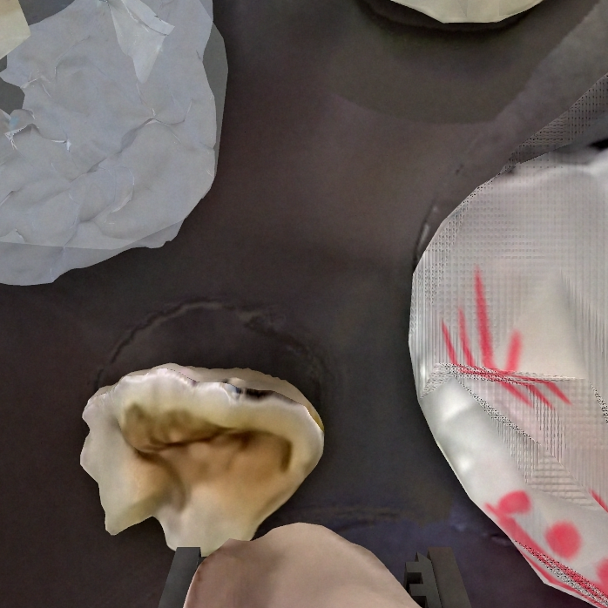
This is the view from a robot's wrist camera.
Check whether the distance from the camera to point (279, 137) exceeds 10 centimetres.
yes
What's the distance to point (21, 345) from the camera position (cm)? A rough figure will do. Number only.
20
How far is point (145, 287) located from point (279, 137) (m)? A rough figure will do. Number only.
0.07
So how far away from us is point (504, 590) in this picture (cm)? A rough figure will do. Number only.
16
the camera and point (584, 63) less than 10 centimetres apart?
no
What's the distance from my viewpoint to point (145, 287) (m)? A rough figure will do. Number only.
0.20
